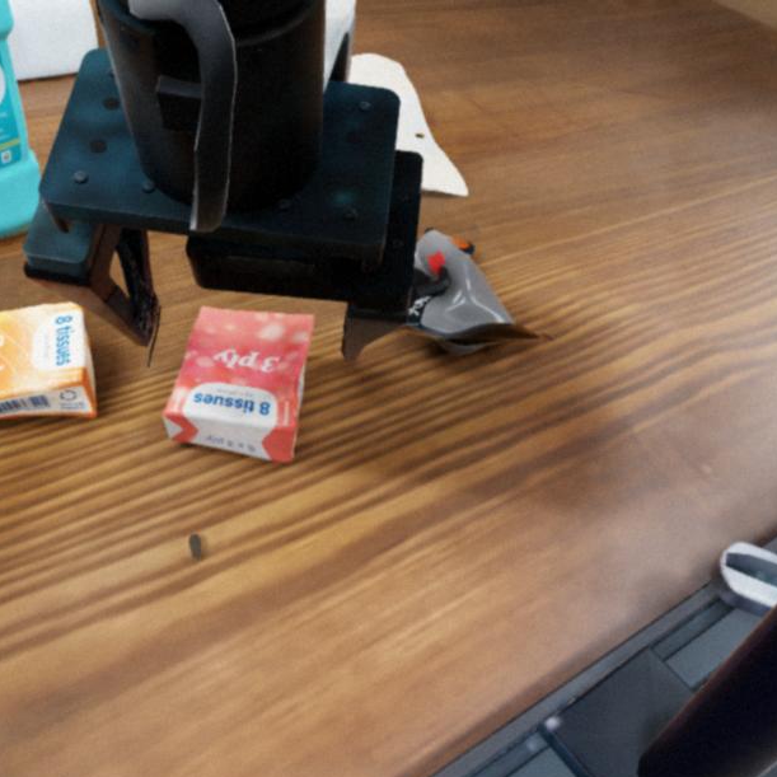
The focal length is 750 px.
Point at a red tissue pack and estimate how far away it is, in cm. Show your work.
Pixel: (215, 394)
Edges: (180, 371), (302, 390)
Size in the image = sqrt((302 - 180)^2 + (390 - 371)^2) = 123 px
True size ≈ 5.4 cm
Distance = focal length * true size / size in the image = 750 * 5.4 / 123 = 32.9 cm
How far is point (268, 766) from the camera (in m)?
0.25
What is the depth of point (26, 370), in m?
0.32
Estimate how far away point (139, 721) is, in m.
0.25
